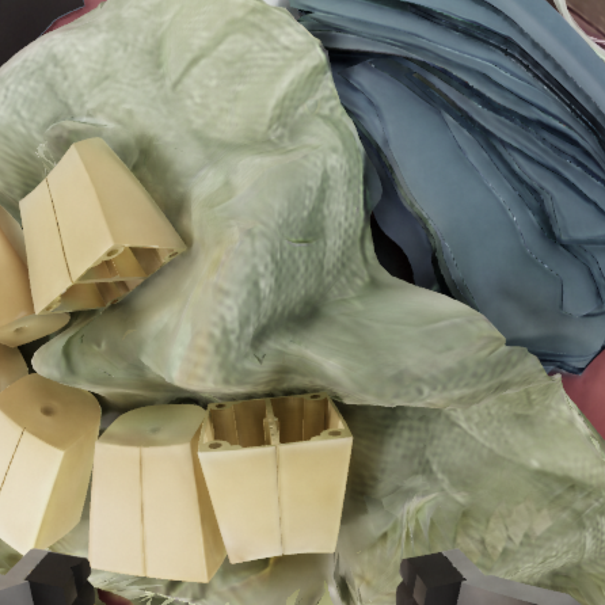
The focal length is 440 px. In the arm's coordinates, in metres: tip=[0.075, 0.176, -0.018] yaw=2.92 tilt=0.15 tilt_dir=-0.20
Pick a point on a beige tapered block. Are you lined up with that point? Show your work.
Beige tapered block: at (299, 502)
Where the gripper would land: (270, 494)
Offset right in the picture ≈ 0.011 m
Offset up in the picture ≈ -0.004 m
Picture right, in the arm's axes = (cos(yaw), sin(yaw)) = (cos(2.92), sin(2.92)) = (-0.976, 0.220)
Picture up, in the arm's axes = (-sin(yaw), cos(yaw)) = (-0.220, -0.976)
Move = offset right × picture right + offset up × picture up = 0.011 × (-0.976, 0.220) + (-0.004) × (-0.220, -0.976) = (-0.010, 0.006) m
Goal = tip + move = (0.075, 0.176) + (-0.010, 0.006) = (0.065, 0.182) m
Length of the move = √((-0.010)² + 0.006²) = 0.012 m
Lined up (within 0.02 m)? 0.012 < 0.02, so yes
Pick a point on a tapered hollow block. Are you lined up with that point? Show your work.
Tapered hollow block: at (69, 240)
Where the gripper would land: (270, 494)
Offset right in the picture ≈ -0.081 m
Offset up in the picture ≈ 0.097 m
Picture right, in the arm's axes = (cos(yaw), sin(yaw)) = (cos(2.92), sin(2.92)) = (-0.976, 0.220)
Picture up, in the arm's axes = (-sin(yaw), cos(yaw)) = (-0.220, -0.976)
Move = offset right × picture right + offset up × picture up = -0.081 × (-0.976, 0.220) + 0.097 × (-0.220, -0.976) = (0.058, -0.112) m
Goal = tip + move = (0.075, 0.176) + (0.058, -0.112) = (0.133, 0.064) m
Length of the move = √(0.058² + (-0.112)²) = 0.126 m
Lined up (within 0.02 m)? 0.126 ≥ 0.02, so no
